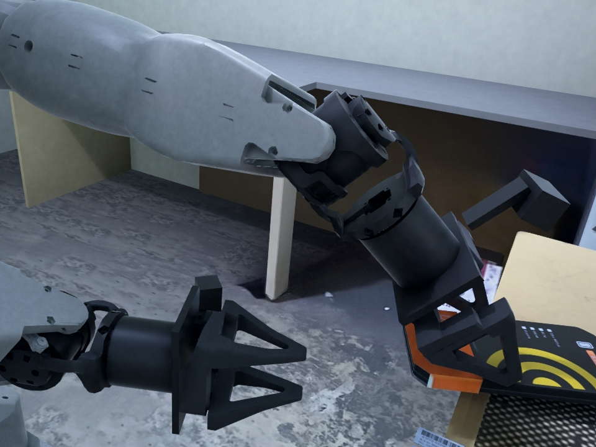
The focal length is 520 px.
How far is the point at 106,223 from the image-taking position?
223.1 cm

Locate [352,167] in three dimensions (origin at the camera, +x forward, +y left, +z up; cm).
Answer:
(35.7, -3.7, 3.8)

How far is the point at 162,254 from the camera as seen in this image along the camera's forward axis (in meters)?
2.04

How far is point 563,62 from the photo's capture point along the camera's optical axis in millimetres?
1758

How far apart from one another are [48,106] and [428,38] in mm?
1718

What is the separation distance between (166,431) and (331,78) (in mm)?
1139

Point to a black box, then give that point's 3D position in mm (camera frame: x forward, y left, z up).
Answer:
[575,360], at (439, -226, -112)

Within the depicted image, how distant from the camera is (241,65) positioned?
0.35 m

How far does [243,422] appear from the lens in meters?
1.33

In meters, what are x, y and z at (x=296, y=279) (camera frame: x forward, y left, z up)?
(1.971, 0.007, -0.212)

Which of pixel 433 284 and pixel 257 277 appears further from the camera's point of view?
pixel 257 277

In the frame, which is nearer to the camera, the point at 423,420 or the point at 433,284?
the point at 433,284

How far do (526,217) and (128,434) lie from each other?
1.18 m

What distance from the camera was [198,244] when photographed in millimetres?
2146

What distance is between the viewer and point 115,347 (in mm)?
403

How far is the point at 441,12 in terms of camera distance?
186.7 cm

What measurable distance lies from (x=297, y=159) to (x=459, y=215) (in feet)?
6.04

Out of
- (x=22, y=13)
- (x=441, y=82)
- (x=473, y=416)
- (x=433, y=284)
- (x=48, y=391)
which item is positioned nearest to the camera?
(x=433, y=284)
